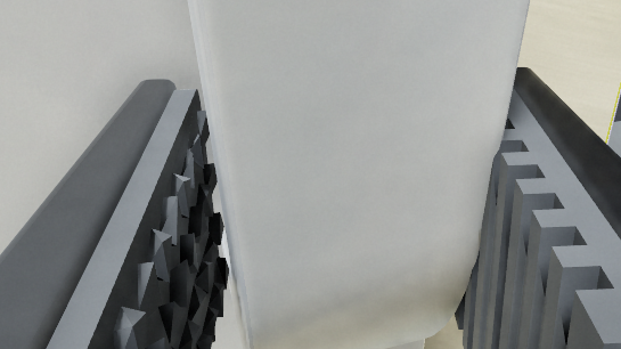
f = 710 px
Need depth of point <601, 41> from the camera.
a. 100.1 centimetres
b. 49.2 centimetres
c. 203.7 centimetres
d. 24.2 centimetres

d.

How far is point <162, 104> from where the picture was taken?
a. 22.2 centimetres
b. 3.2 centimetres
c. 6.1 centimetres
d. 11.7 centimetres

c.

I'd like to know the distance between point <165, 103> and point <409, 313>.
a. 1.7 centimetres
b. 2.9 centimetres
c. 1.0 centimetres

b.

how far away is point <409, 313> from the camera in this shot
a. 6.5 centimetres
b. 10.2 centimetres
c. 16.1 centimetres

a.

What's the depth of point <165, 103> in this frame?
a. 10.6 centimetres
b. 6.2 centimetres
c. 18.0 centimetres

b.

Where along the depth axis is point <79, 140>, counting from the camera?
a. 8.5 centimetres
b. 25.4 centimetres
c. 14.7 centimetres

a.

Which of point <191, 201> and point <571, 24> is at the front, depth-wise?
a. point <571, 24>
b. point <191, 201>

b.

